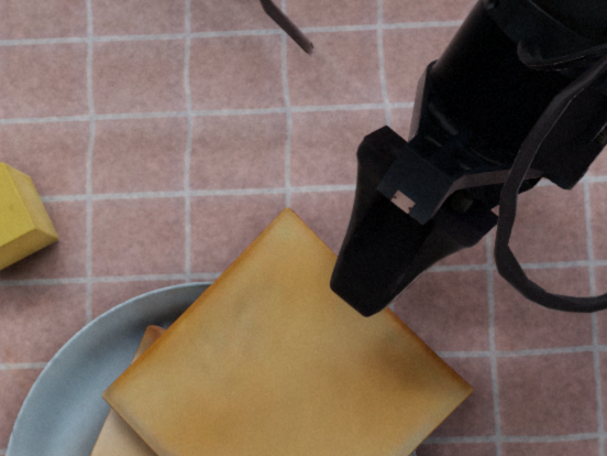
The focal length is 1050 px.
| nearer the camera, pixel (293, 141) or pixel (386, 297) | Pixel (386, 297). |
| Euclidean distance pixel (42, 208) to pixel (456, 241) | 22.0 cm. |
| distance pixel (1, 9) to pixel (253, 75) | 12.9 cm. |
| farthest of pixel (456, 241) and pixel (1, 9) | Pixel (1, 9). |
